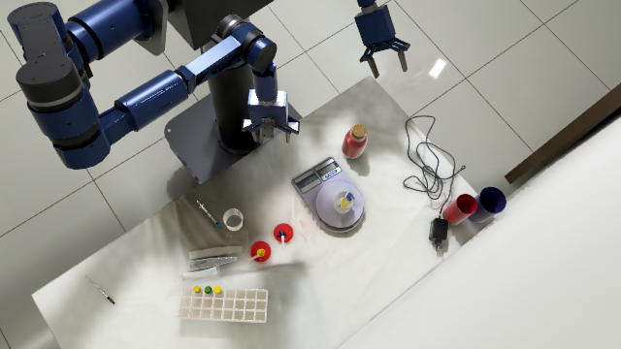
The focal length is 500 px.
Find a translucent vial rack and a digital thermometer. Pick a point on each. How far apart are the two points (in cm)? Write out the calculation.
Translucent vial rack: pixel (215, 307), depth ≈ 138.2 cm
Digital thermometer: pixel (203, 265), depth ≈ 143.6 cm
Difference across the image ≈ 11.7 cm
Depth difference = 143.6 - 138.2 = 5.4 cm
Distance = √(difference across the image² + depth difference²) = √(11.7² + 5.4²) = 12.9 cm
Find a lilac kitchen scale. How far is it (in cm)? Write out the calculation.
Location: (319, 191)
Edges: (311, 167), (353, 227)
Size in pixels = √((353 - 311)² + (227 - 167)²) = 73 px
True size ≈ 22.9 cm
Distance = focal length · true size / size in pixels = 500 · 22.9 / 73 = 156.8 cm
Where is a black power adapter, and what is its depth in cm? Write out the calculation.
Location: (435, 234)
Edges: (436, 250), (440, 216)
Size in pixels = √((440 - 436)² + (250 - 216)²) = 34 px
True size ≈ 10.4 cm
Distance = focal length · true size / size in pixels = 500 · 10.4 / 34 = 152.9 cm
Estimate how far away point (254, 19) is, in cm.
267.6
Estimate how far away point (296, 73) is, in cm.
258.0
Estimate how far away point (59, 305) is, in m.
1.383
